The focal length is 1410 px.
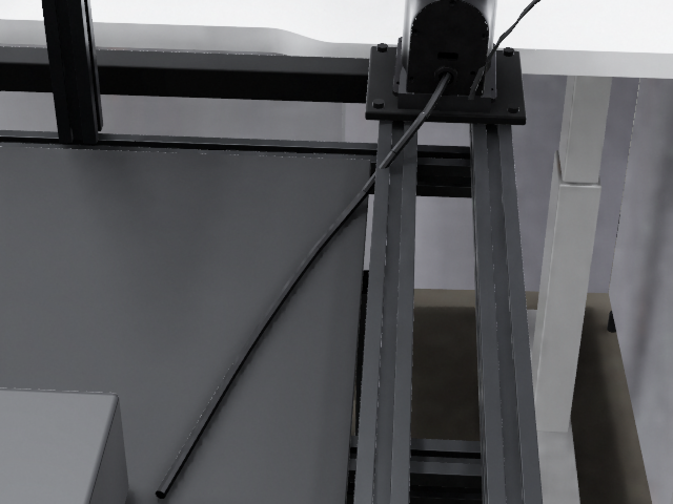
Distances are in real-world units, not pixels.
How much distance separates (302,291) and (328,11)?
0.415 meters

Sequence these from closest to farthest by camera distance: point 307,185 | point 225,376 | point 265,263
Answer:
point 225,376, point 265,263, point 307,185

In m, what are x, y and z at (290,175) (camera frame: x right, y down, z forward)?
(-0.035, -0.058, 1.071)

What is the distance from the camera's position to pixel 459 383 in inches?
79.05

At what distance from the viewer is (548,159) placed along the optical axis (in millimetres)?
2001

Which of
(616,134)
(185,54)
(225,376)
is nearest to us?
(225,376)

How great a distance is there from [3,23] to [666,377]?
2.958ft

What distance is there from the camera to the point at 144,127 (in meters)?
2.002

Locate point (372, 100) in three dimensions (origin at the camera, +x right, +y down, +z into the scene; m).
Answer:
(0.028, -0.119, 1.101)

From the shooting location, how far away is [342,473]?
812 millimetres

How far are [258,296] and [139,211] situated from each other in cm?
13.7

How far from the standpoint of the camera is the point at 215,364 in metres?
0.889

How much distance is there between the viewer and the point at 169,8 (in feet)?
4.225

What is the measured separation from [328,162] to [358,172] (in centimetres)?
2.7

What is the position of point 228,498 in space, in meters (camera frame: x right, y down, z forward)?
(-0.061, 0.139, 0.795)

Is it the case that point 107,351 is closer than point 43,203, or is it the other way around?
point 107,351

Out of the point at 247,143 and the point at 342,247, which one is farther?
the point at 247,143

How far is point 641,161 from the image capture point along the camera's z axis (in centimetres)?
189.6

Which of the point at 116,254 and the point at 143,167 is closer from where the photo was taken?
the point at 116,254

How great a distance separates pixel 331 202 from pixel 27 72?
30.6 cm

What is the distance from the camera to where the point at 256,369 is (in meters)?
0.886

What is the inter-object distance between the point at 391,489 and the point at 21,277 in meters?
0.333

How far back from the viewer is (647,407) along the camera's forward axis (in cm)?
182.3
